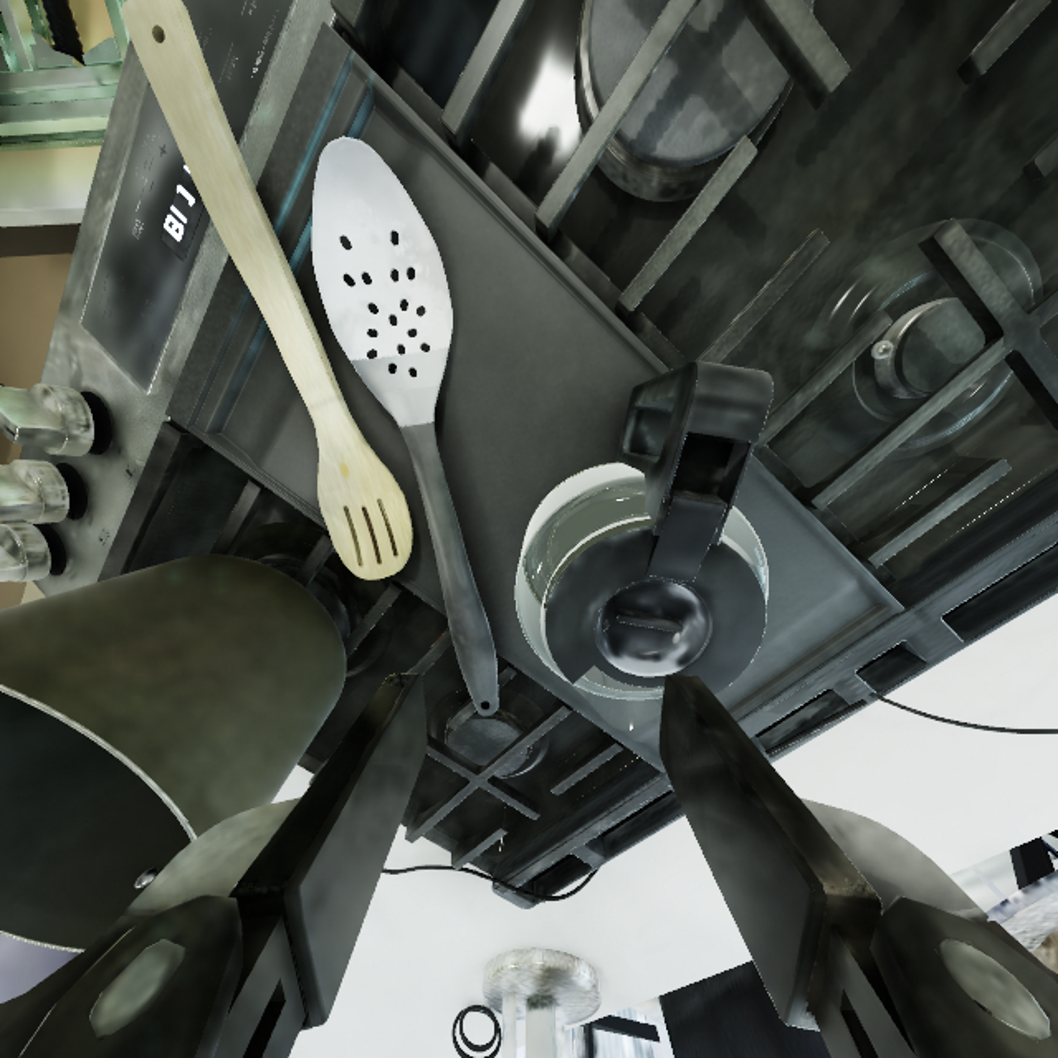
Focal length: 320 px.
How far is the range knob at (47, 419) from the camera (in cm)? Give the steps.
Actual size ~ 4.9 cm
Edges: (47, 383), (47, 452)
Size in pixels = 452 - 383 = 69 px
Depth = focal length * actual size / size in pixels = 320 * 4.9 / 69 = 22.7 cm
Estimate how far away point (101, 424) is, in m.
0.247
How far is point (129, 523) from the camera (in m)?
0.236
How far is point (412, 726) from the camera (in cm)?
6.3
